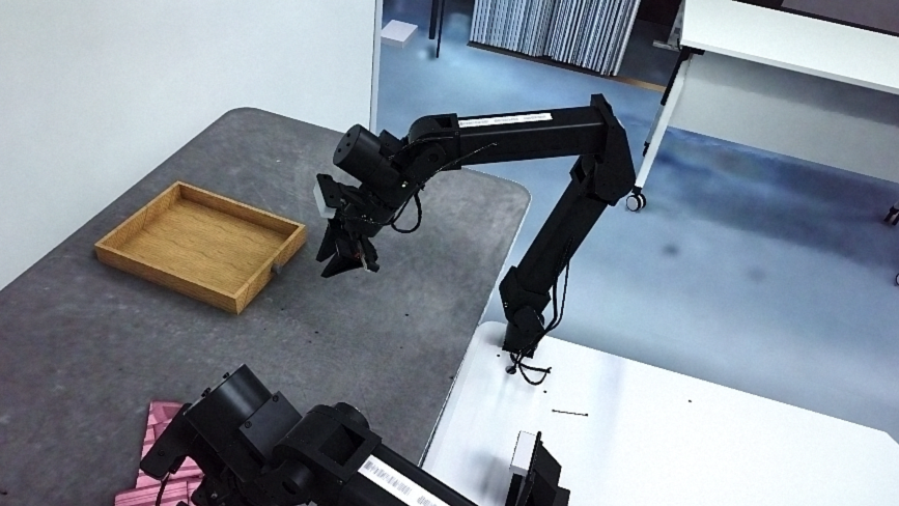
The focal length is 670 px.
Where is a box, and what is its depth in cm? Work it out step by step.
Location: (246, 256)
Endpoints: (131, 216), (279, 273)
Size in the image = √((279 − 131)² + (273 − 216)²) = 159 px
Physical size ≈ 30.7 cm
Depth = focal length × physical size / size in the image = 670 × 30.7 / 159 = 129.4 cm
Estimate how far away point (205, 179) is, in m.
1.43
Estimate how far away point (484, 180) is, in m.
1.55
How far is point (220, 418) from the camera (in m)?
0.52
